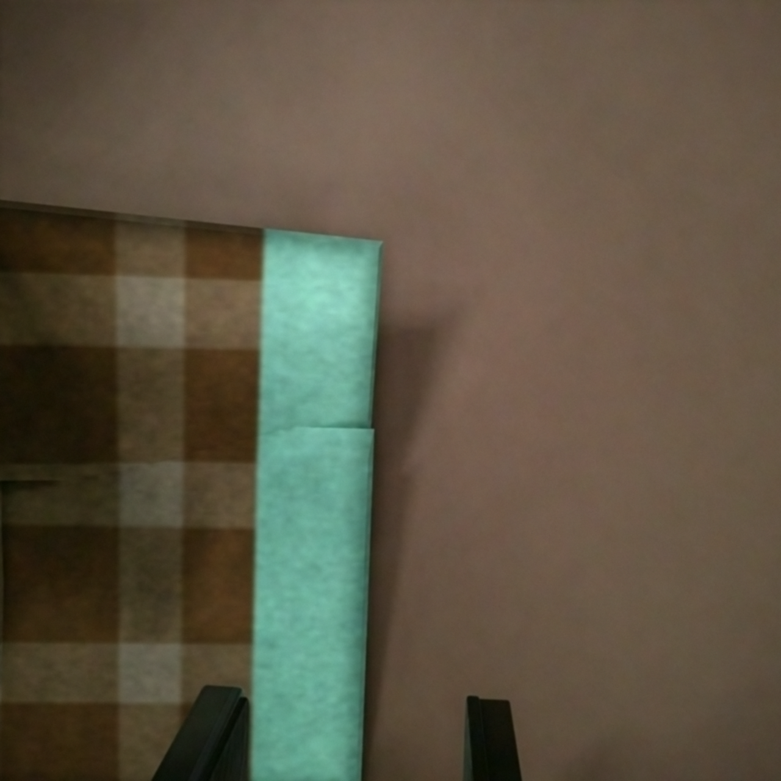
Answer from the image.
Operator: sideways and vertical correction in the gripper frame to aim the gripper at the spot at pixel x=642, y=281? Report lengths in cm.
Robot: 6.3cm right, 8.1cm up
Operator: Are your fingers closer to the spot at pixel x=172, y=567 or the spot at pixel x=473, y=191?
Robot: the spot at pixel x=172, y=567
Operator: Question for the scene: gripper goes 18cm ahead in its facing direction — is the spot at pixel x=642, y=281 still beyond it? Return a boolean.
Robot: false
